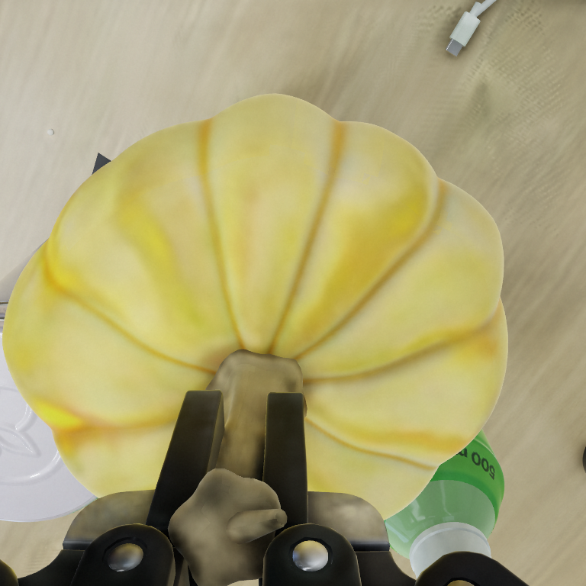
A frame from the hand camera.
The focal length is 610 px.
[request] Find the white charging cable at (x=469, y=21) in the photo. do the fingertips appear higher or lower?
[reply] lower
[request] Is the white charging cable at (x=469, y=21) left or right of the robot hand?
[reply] right
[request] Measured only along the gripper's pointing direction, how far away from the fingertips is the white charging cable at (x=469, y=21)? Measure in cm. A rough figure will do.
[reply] 26
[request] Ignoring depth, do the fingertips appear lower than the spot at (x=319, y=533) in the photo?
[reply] no
